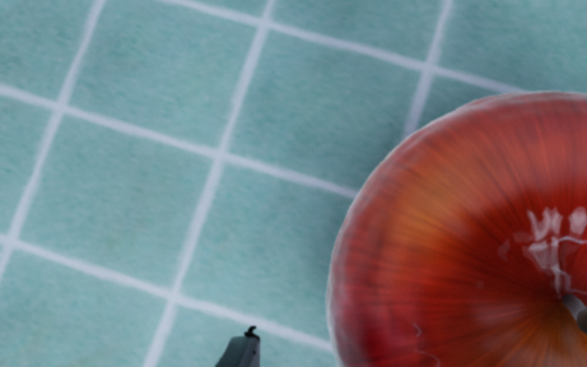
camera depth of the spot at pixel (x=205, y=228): 177 mm
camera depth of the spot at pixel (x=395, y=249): 109 mm
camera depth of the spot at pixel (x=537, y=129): 109 mm
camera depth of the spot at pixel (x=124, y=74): 185 mm
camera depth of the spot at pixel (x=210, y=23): 186 mm
